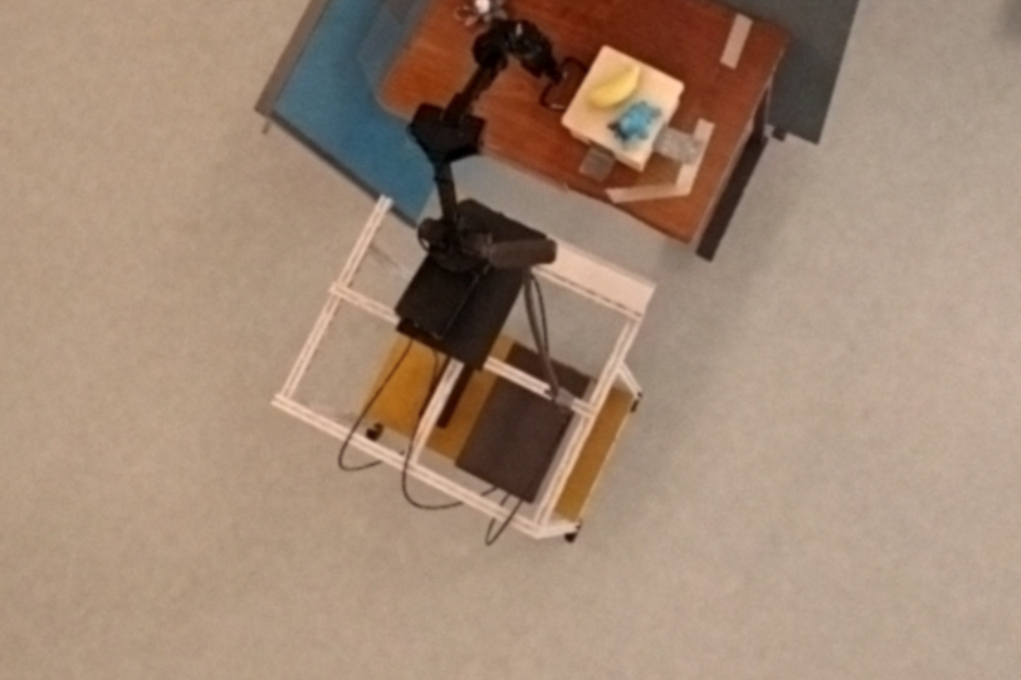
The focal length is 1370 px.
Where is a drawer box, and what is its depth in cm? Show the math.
Pixel: (657, 90)
Edges: (581, 84), (661, 128)
Size in pixels = √((661 - 581)² + (128 - 84)²) = 91 px
True size ≈ 15.1 cm
Distance from the camera = focal length × true size / size in pixels = 1370 × 15.1 / 91 = 227.3 cm
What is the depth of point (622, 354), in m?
2.262
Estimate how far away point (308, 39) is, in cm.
234.8
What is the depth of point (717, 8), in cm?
235.4
